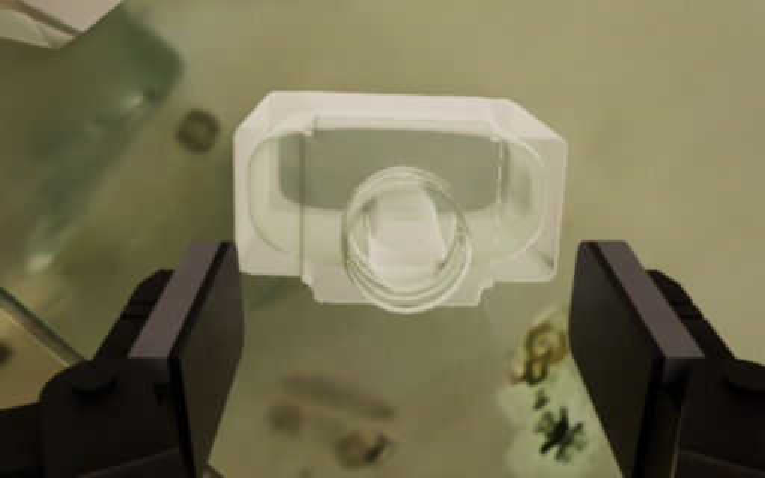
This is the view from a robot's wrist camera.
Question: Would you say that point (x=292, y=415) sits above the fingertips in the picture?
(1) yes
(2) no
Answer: (2) no

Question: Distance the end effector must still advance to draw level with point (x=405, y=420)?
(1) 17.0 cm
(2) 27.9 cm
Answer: (1) 17.0 cm

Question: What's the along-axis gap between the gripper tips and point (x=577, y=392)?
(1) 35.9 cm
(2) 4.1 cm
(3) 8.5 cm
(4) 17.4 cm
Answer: (4) 17.4 cm

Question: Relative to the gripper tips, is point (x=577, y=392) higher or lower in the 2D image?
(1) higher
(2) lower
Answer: (2) lower

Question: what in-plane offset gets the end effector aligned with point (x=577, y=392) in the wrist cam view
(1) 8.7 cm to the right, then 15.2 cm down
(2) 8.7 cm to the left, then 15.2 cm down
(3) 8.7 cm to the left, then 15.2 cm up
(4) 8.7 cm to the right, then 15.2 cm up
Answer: (1) 8.7 cm to the right, then 15.2 cm down

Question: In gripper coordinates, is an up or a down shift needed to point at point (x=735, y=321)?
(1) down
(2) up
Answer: (1) down

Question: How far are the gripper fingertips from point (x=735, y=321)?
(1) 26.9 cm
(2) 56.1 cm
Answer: (1) 26.9 cm

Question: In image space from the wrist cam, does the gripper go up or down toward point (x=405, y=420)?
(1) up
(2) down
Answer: (2) down

